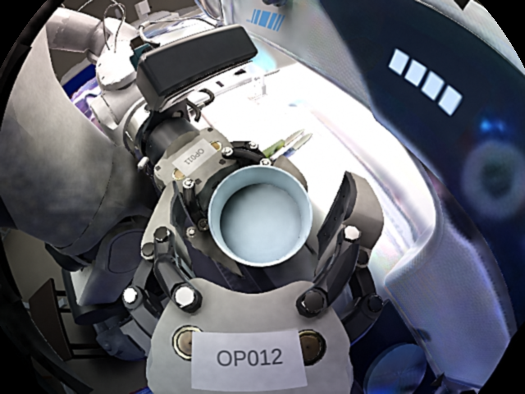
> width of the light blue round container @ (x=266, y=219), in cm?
6.9cm, roughly.
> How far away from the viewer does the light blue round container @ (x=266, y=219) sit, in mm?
About 157mm.
